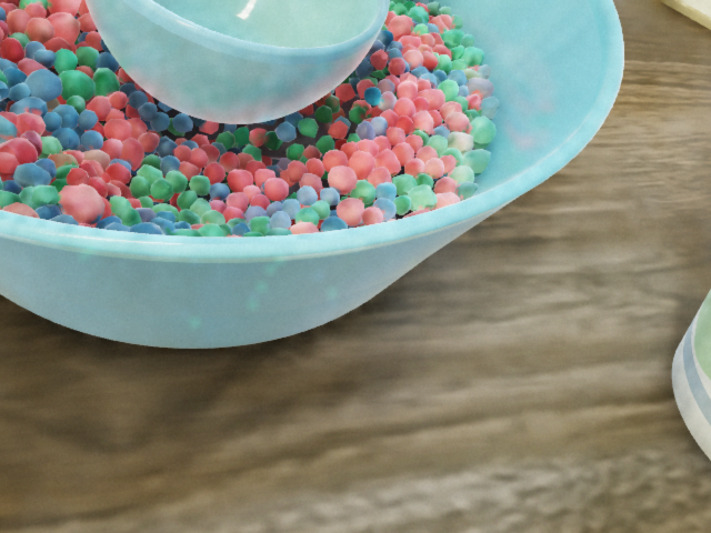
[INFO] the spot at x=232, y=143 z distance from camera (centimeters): 17.9
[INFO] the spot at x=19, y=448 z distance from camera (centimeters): 14.7
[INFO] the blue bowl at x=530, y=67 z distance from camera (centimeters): 18.0
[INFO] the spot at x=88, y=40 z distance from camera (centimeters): 17.3
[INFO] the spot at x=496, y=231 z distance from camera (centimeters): 21.0
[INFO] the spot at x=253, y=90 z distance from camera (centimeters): 14.2
